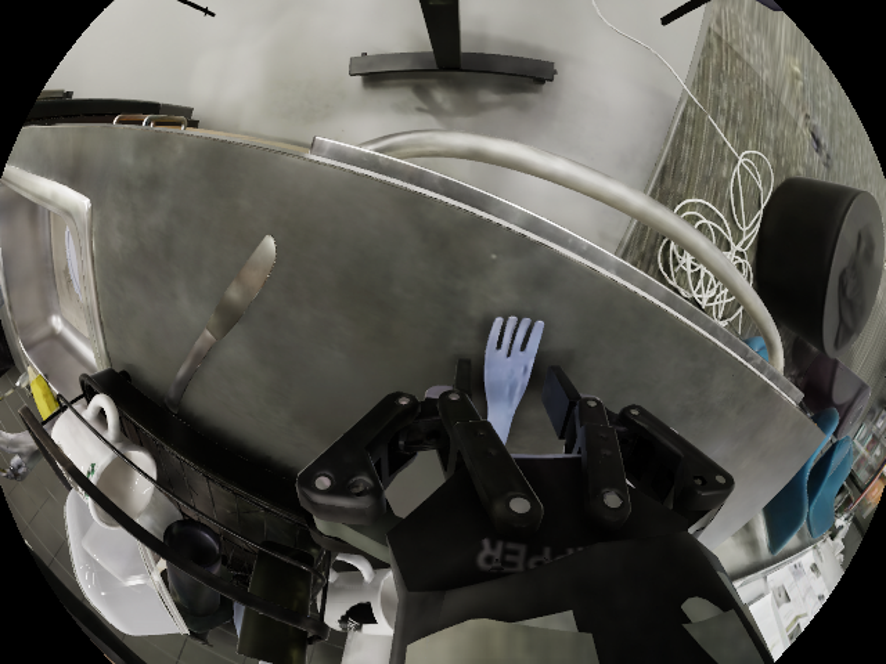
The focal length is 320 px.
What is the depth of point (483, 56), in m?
0.664
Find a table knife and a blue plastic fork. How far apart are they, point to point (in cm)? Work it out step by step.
Table knife: pixel (213, 328), depth: about 17.4 cm
Blue plastic fork: pixel (500, 382), depth: about 17.5 cm
Difference across the image: about 18.3 cm
Depth difference = 17.5 - 17.4 = 0.1 cm
Distance = sqrt(difference across the image^2 + depth difference^2) = sqrt(18.3^2 + 0.1^2) = 18.3 cm
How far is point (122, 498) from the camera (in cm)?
15.7
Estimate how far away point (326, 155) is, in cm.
16.7
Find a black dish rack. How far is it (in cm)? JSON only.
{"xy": [299, 623], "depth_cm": 11.8}
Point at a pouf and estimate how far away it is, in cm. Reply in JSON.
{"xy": [792, 257], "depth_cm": 66.9}
